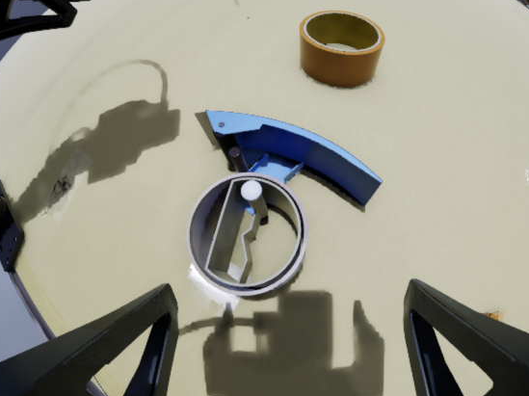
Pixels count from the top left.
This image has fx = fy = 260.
Left or right: which way must the jaws travel to line up with the brown tape roll at [329, 30]?
A. right
B. left

A.

Question for the scene: gripper goes 30 cm ahead in its facing direction — is the blue curved panel at [263, 151] still beyond it?
A. No
B. Yes

A.

Left or right: where is the blue curved panel at [263, 151] relative to the jaws?
A. right
B. left

B.

From the tips of the fingers, how far is it to the pale hollow cylinder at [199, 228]?
A. 45 cm
B. 11 cm
C. 90 cm
D. 23 cm

B.

The point at [492, 69], left of the hand or right of it?
A. left
B. right

B.

How far to the left or right of where the gripper is pointing is the point at [419, 203]?
A. right 12 cm
B. left 12 cm

A.

The point at [381, 249] closer than 6 cm to the fingertips?
A. No
B. Yes

A.

